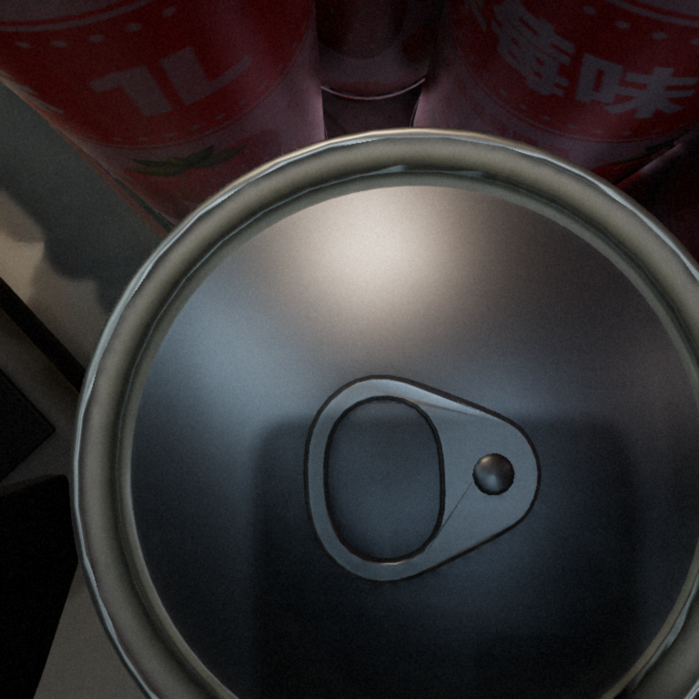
the spot at (302, 37) distance to camera: 17 centimeters
depth to the spot at (510, 126): 18 centimeters
farther target (the spot at (483, 602), the spot at (34, 340)): The spot at (34, 340)
distance from camera to the spot at (2, 473): 97 centimeters
the spot at (34, 340) to the spot at (483, 602) dist: 110 centimeters
depth of the spot at (56, 52): 11 centimeters
viewer distance to the spot at (652, 32): 12 centimeters
distance the spot at (652, 32) to the spot at (56, 52): 10 centimeters
